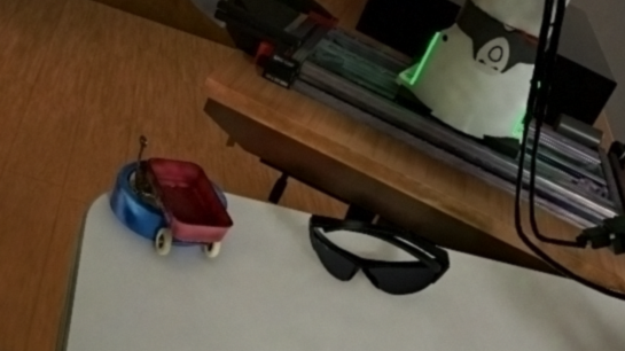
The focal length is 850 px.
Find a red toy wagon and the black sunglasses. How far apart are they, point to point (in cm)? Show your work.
Red toy wagon: at (182, 185), depth ≈ 73.7 cm
Black sunglasses: at (392, 274), depth ≈ 79.3 cm
Offset in the image plane ≈ 20.2 cm
Depth offset = 79.3 - 73.7 = 5.6 cm
Total distance = sqrt(offset in the image plane^2 + depth offset^2) = sqrt(20.2^2 + 5.6^2) = 21.0 cm
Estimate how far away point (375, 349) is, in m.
0.692
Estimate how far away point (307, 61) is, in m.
1.045
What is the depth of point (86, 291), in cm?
60.8
